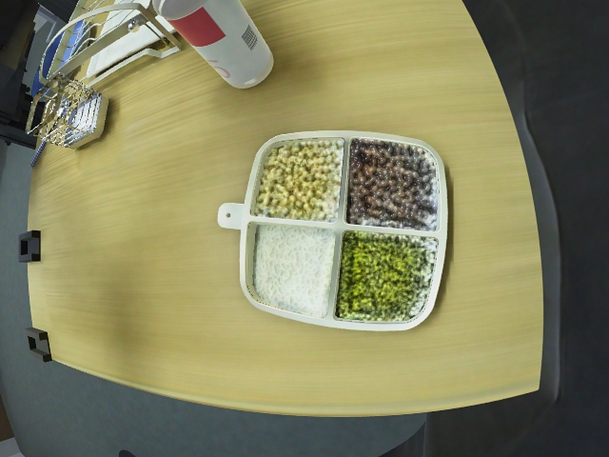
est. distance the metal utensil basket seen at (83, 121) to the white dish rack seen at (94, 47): 123 millimeters
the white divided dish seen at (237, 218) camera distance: 262 millimeters
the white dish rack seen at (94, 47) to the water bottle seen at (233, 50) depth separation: 61 millimeters
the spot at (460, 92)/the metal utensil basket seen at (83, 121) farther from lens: the metal utensil basket seen at (83, 121)
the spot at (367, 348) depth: 247 millimeters
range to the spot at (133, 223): 328 millimeters
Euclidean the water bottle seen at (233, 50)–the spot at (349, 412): 355 millimeters
